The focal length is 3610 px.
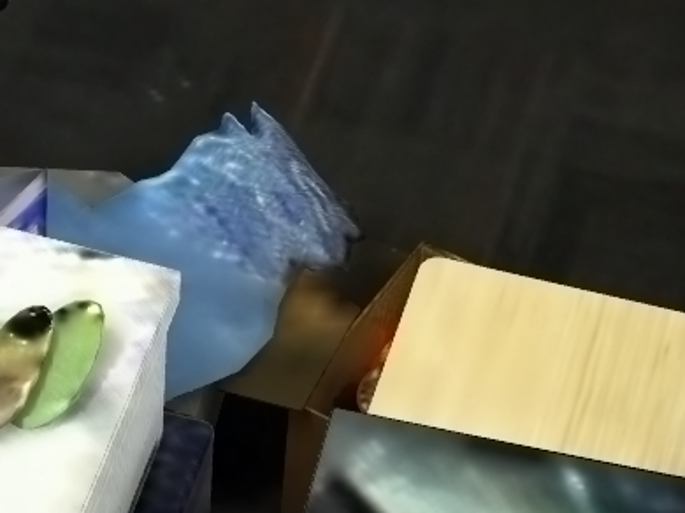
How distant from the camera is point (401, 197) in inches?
198.70

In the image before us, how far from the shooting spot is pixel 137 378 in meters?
3.423

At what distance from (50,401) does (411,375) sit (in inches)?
17.77

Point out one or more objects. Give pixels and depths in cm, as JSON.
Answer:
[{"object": "flat ovals", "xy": [39, 355], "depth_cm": 339.8}]

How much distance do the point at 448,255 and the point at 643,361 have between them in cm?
98.8

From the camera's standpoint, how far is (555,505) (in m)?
3.228

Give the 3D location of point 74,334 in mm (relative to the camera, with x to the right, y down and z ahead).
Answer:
(-254, 74, 3417)

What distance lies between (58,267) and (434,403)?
1.363ft

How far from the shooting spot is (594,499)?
3235 mm

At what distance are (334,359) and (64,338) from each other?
3.844 ft

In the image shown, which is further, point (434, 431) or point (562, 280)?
point (562, 280)

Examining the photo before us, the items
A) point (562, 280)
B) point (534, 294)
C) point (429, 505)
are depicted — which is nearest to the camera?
point (429, 505)

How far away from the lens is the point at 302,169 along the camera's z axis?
4.755m

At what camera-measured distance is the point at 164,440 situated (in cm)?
368.5

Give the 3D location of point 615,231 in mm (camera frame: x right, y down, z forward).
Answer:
(379, -35, 5027)

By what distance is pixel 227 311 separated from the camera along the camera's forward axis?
456.0 centimetres

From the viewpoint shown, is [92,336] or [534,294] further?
[534,294]

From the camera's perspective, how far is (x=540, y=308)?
12.286ft
